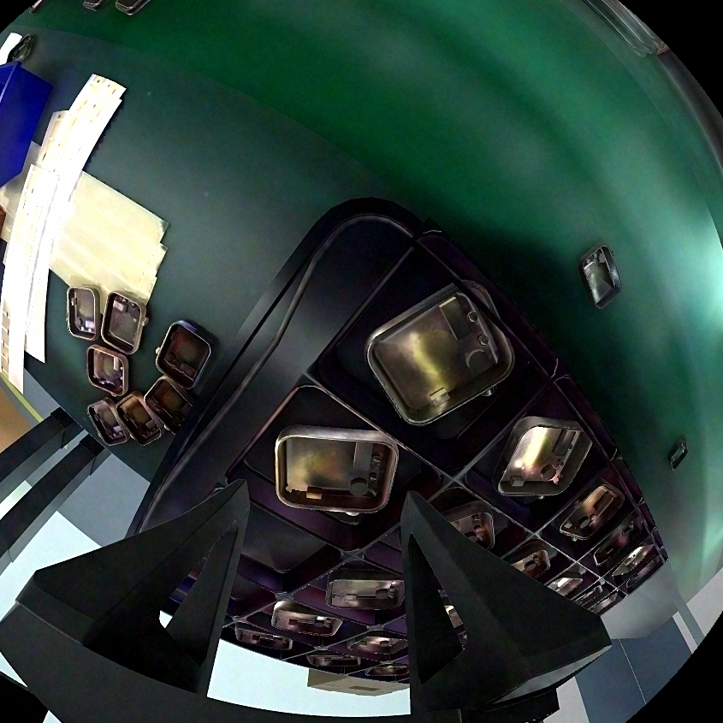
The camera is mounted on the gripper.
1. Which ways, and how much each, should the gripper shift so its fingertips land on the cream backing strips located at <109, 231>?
left by 176 millimetres, up by 108 millimetres and forward by 128 millimetres
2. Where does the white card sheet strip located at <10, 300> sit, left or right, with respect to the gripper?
left
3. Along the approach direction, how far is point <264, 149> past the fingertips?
130 millimetres
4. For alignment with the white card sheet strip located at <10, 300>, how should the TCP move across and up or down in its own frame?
left by 335 millimetres and up by 67 millimetres
